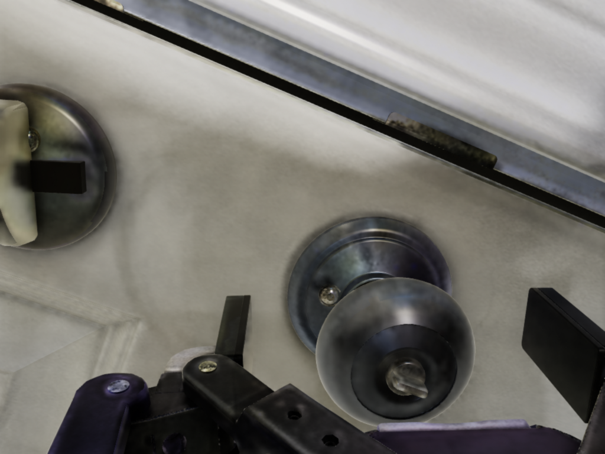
the point at (438, 375) distance from lens ... 6 in.
more distant of the point at (124, 412) / the point at (340, 204) ... The point at (340, 204).
range to the point at (315, 149) ... 8 in.
farther from camera (the point at (241, 273) vs the point at (535, 119)) ... The point at (241, 273).
the point at (288, 3) depth ... 6 in.
